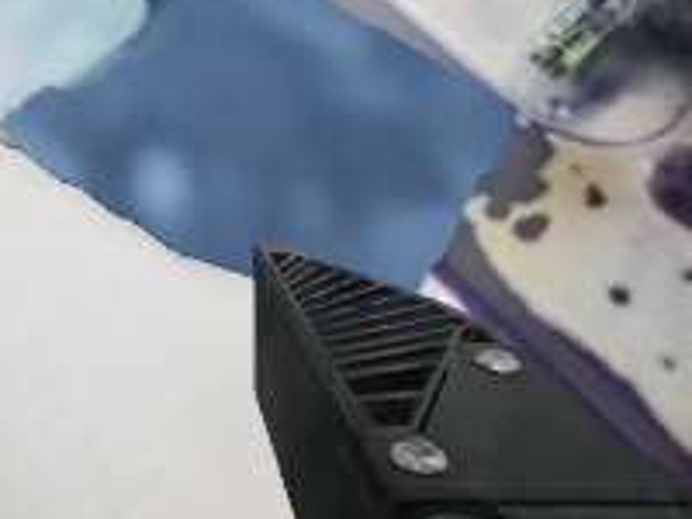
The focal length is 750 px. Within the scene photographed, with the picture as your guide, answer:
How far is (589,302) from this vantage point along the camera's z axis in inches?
10.22

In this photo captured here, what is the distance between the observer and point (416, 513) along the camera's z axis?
68 mm

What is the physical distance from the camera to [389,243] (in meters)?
0.246

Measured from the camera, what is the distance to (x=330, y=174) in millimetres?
247

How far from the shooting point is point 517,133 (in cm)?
27.0

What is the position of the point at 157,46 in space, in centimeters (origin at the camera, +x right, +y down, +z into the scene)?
(-6.5, -7.4, 24.3)

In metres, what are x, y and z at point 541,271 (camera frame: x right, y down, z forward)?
(0.054, 0.000, 0.259)

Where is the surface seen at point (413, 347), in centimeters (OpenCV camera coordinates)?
(0.6, 0.9, 9.6)

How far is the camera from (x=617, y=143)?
0.912ft

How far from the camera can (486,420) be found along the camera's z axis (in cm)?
8.2

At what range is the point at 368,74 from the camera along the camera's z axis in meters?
0.260

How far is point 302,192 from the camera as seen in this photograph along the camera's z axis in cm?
24.3
